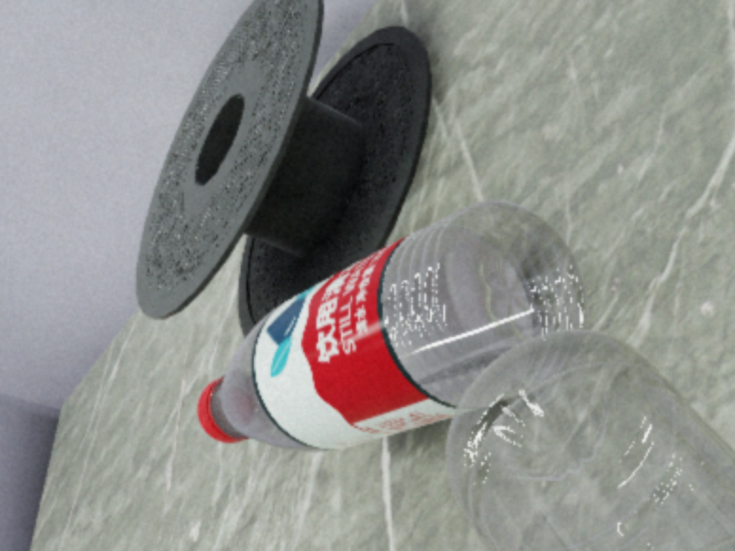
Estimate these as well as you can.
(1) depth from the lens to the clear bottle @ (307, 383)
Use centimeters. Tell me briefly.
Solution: It's 33.6 centimeters away.
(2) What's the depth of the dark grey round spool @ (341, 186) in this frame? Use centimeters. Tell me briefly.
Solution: I'd say 50.0 centimeters.
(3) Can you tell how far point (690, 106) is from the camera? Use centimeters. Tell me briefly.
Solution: Estimated at 29.6 centimeters.
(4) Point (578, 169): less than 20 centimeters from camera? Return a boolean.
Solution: false
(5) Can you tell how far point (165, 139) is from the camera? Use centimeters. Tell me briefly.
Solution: Maybe 69.3 centimeters.
